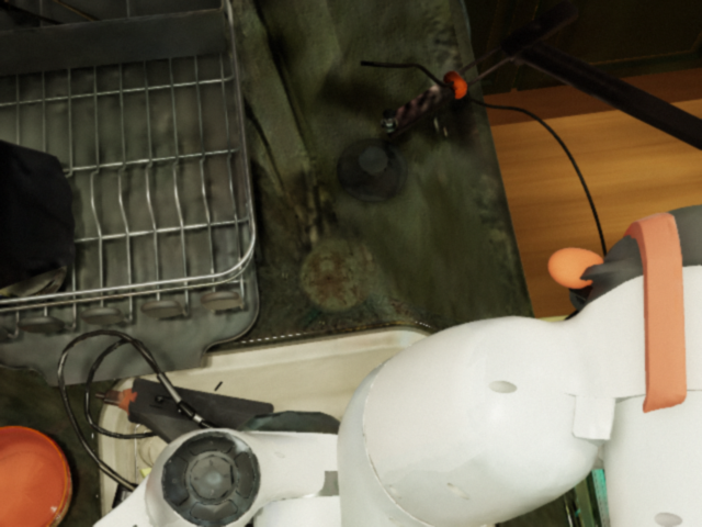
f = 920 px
From the lens, the grey dish rack at (148, 309) is about 35 in away.
The camera depth at the dark sink stopper at (383, 174) is 43 in.
The distance between the camera and the surface at (125, 145) comes out to 43 in.
The dark sink stopper at (383, 174) and the surface at (163, 340) sit about 13 in from each other.
The distance between the lens and the surface at (36, 509) is 37 in.
The distance between the camera and the surface at (163, 340) comes out to 40 in.
The surface at (218, 359) lies at roughly 41 in from the camera.
The distance between the camera and the surface at (502, 42) comes out to 41 in.
